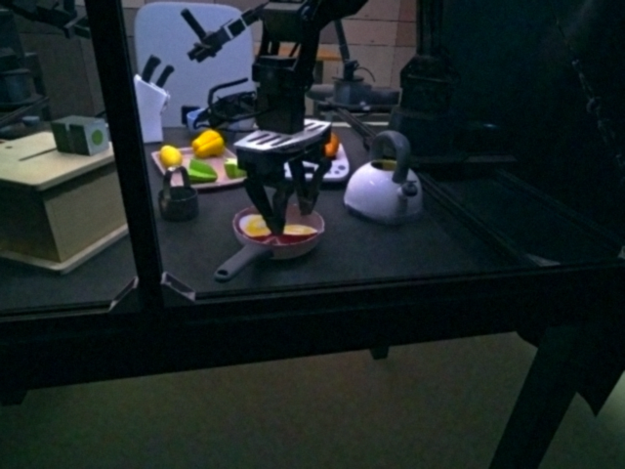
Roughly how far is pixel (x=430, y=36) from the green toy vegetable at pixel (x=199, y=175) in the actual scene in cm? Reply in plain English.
approx 46.1 cm
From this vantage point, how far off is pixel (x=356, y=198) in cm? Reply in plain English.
62.1 cm or so.
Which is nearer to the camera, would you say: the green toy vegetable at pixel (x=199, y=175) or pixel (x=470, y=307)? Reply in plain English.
I'd say pixel (x=470, y=307).
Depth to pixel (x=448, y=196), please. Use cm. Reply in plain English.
Close to 67.1 cm.
